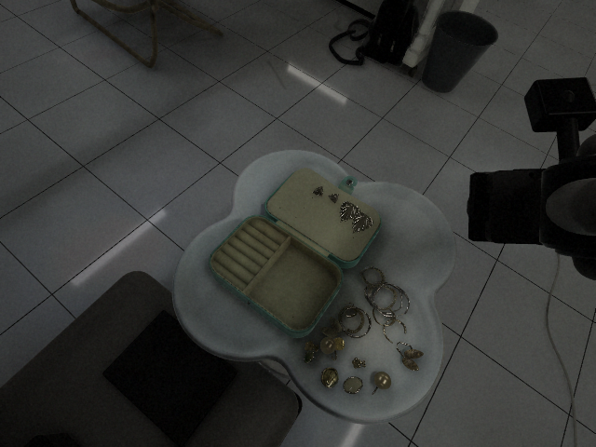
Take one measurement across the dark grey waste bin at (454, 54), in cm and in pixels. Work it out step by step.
True size ≈ 20.1 cm
Edge pixels: (434, 34), (472, 67)
Apparent size = sqrt((472 - 434)^2 + (67 - 34)^2) = 50 px
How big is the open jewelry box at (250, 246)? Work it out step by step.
True size ≈ 9.4 cm
Edge pixels: (225, 277), (268, 225)
Apparent size = sqrt((268 - 225)^2 + (277 - 225)^2) = 67 px
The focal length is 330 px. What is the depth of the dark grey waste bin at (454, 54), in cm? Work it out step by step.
Depth = focal length * true size / apparent size = 330 * 20.1 / 50 = 132.7 cm
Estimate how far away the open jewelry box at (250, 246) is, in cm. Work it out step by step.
Depth = focal length * true size / apparent size = 330 * 9.4 / 67 = 46.3 cm
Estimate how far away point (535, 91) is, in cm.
28.0
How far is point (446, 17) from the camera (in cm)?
132.3
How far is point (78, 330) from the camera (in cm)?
63.7
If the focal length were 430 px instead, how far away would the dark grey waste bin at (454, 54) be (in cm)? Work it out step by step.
Depth = focal length * true size / apparent size = 430 * 20.1 / 50 = 172.9 cm
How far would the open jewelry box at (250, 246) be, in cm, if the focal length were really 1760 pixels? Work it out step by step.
Depth = focal length * true size / apparent size = 1760 * 9.4 / 67 = 246.9 cm
